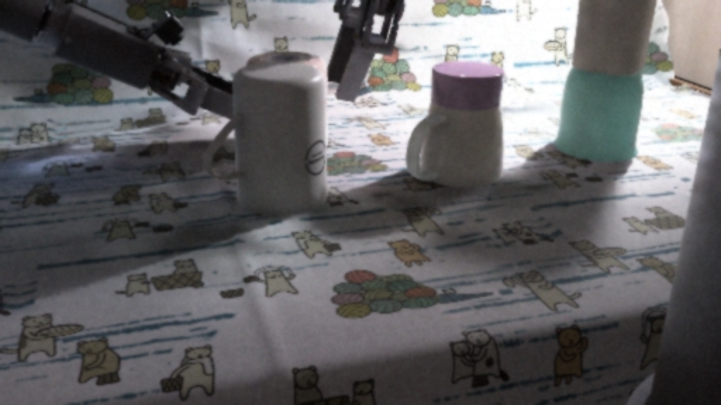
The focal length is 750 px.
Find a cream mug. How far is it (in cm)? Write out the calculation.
Location: (461, 134)
Edge pixels: (454, 61), (454, 187)
Apparent span = 187 − 61 = 126 px
True span ≈ 11.7 cm
Distance from the camera = focal length × true span ÷ apparent span = 750 × 11.7 ÷ 126 = 69.6 cm
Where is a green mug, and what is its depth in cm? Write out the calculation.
Location: (607, 124)
Edge pixels: (560, 110), (640, 119)
Apparent span = √((640 − 560)² + (119 − 110)²) = 81 px
True span ≈ 7.9 cm
Distance from the camera = focal length × true span ÷ apparent span = 750 × 7.9 ÷ 81 = 73.1 cm
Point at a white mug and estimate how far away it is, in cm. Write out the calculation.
Location: (292, 153)
Edge pixels: (262, 63), (266, 214)
Apparent span = √((266 − 262)² + (214 − 63)²) = 151 px
True span ≈ 12.7 cm
Distance from the camera = focal length × true span ÷ apparent span = 750 × 12.7 ÷ 151 = 63.1 cm
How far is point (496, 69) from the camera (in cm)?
68.1
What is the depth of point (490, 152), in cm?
68.2
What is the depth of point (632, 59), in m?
0.718
